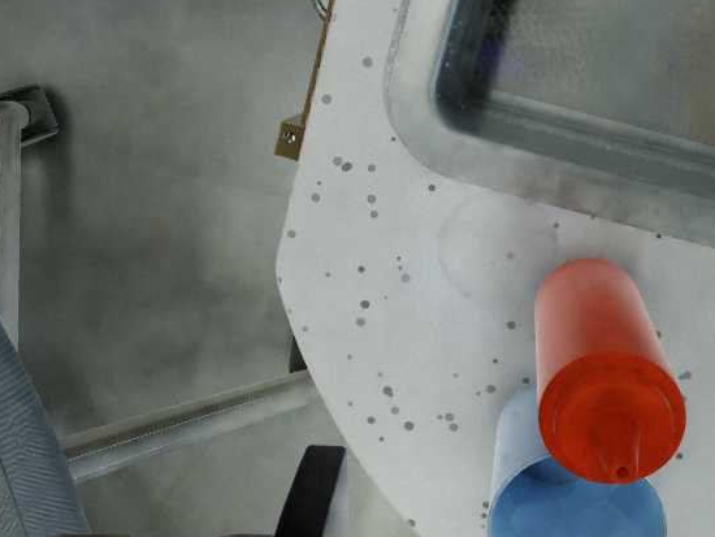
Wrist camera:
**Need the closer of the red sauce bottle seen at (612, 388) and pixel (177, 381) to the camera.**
the red sauce bottle seen at (612, 388)

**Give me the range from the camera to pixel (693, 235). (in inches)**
about 11.4 inches

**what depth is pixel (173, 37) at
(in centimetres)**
about 85.2 centimetres

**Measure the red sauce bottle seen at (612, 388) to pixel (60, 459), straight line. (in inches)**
about 14.1 inches

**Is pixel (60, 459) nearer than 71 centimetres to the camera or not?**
yes

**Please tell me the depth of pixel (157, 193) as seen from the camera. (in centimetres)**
about 89.0 centimetres

